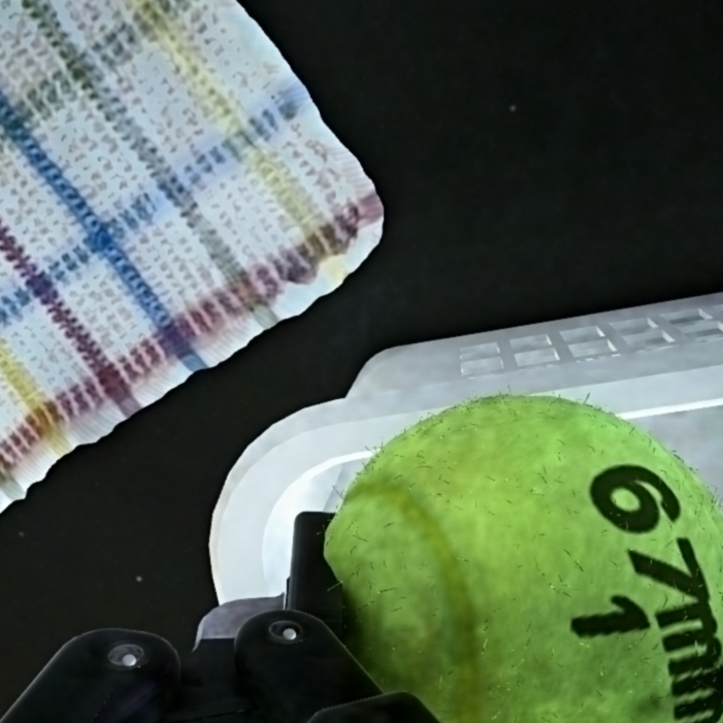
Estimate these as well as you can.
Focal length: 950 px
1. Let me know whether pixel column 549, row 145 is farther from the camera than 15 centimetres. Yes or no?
yes
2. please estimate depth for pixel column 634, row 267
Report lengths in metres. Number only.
0.304
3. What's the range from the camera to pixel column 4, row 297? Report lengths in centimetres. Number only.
31.6
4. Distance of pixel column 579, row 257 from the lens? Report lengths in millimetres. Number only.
304
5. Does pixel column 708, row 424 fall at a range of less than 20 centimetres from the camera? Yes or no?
no
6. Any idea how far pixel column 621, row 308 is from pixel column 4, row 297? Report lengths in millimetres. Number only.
202
